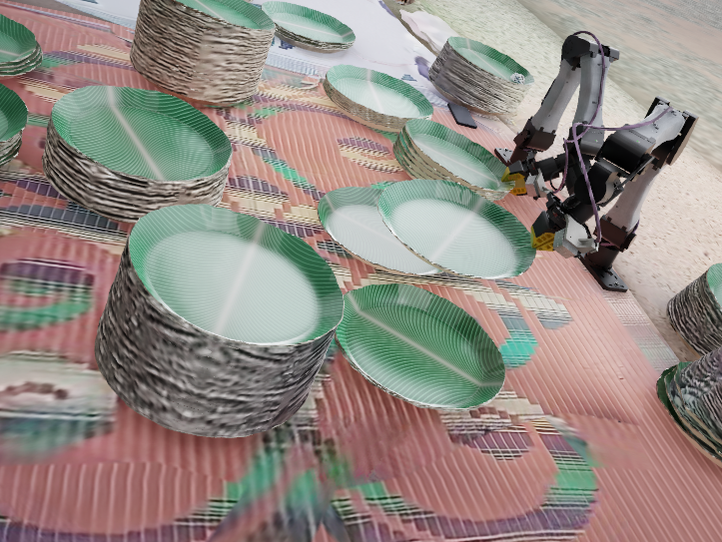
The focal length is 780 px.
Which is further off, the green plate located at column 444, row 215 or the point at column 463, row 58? point at column 463, row 58
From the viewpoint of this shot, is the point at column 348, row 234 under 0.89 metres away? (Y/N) N.
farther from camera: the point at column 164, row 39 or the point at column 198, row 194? point at column 164, row 39
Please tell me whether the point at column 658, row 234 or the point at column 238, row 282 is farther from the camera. point at column 658, row 234
